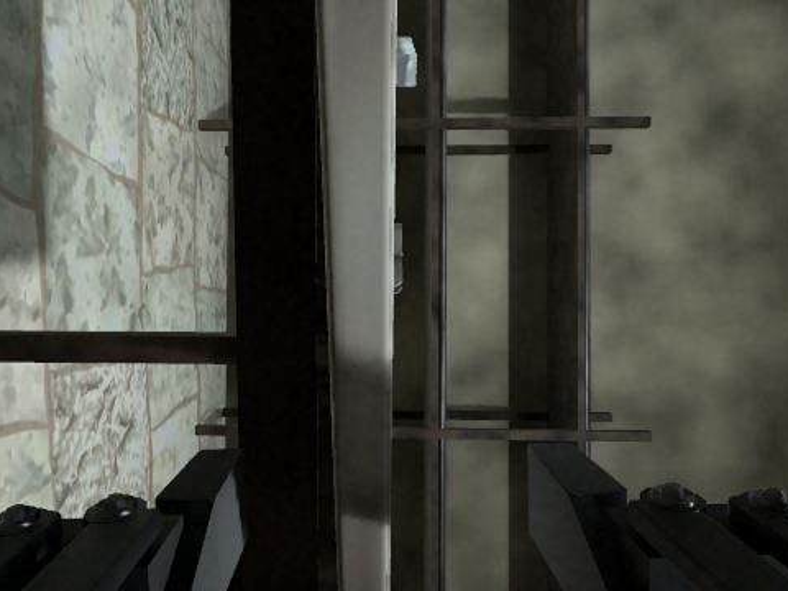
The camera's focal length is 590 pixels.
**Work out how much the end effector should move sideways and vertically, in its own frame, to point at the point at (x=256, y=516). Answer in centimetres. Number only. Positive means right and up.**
(-4.3, -5.8)

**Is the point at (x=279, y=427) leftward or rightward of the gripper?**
left

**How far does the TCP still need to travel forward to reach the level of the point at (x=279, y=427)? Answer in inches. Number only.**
4.6

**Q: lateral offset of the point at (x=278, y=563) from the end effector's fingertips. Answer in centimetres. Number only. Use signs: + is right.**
-3.5

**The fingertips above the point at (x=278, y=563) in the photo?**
yes

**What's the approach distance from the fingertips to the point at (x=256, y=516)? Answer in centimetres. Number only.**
11.6

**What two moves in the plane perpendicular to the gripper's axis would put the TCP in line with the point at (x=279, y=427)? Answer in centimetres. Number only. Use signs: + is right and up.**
(-3.4, -2.5)

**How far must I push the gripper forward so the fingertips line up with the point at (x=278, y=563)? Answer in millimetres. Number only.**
116

